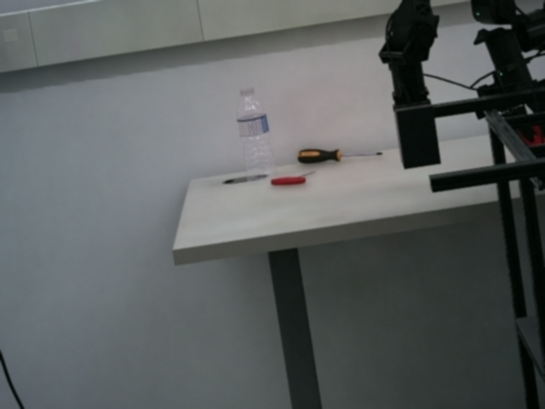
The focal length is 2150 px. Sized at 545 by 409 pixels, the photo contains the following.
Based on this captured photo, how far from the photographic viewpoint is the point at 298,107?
4.69 meters

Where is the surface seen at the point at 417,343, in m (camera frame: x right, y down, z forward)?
(0.323, 0.310, 4.780)

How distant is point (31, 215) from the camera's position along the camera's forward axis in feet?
15.49

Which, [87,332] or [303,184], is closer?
[303,184]

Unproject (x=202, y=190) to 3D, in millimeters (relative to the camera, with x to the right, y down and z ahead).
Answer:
(-149, -30, 4538)

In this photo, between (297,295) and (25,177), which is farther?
(25,177)

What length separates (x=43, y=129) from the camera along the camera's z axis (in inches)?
184.67

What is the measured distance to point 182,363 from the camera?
15.691 feet

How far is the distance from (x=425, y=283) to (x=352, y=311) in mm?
174

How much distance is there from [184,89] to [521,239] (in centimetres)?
81.3

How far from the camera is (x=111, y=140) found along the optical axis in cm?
469.6

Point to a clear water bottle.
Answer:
(249,120)

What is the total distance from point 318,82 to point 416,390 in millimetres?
727

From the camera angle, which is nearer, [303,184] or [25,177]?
[303,184]

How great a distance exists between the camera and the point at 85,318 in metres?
4.76

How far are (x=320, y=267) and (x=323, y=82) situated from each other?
411mm

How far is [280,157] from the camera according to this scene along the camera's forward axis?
4.71 m

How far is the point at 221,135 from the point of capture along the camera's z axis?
4.70 m
